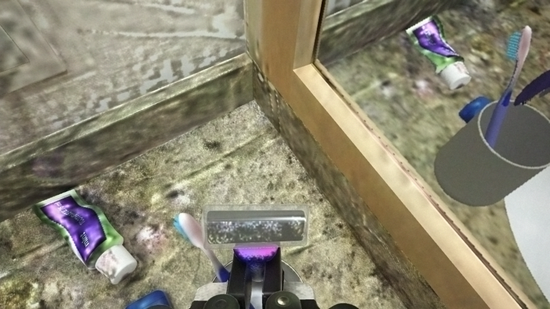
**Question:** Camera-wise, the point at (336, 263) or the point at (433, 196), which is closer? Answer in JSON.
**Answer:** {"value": "point at (433, 196)"}

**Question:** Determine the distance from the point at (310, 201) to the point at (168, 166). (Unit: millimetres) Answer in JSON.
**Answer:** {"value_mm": 177}

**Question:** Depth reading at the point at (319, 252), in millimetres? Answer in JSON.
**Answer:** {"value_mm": 394}

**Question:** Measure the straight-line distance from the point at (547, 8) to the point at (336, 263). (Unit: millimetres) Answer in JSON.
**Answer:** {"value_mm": 305}

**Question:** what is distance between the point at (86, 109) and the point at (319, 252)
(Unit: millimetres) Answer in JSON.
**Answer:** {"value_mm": 288}

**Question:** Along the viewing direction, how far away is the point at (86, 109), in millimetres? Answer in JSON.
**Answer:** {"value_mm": 365}

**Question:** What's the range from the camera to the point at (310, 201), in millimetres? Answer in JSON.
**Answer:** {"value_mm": 421}

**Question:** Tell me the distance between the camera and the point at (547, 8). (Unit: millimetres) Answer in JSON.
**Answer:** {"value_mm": 144}

